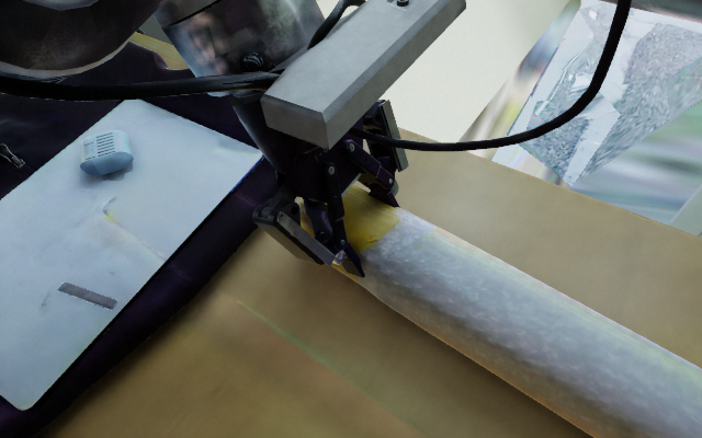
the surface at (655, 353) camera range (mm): 309
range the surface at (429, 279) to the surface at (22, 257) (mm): 363
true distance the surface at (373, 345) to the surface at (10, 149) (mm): 441
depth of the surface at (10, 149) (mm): 505
